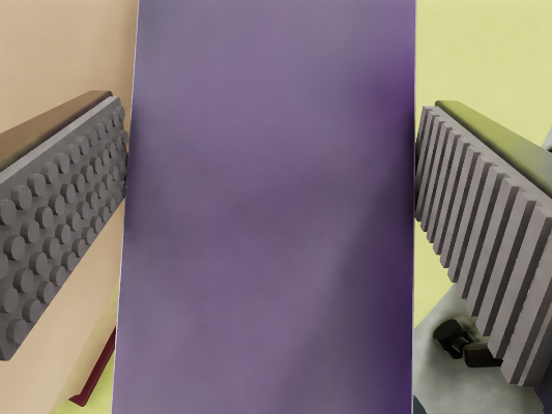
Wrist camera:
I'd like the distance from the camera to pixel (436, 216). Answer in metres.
0.08 m
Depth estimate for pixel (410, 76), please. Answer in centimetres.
10 cm
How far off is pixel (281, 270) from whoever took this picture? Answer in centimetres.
9 cm
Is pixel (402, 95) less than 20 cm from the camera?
Yes
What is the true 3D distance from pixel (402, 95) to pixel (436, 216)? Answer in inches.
1 in
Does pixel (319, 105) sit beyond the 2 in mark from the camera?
Yes
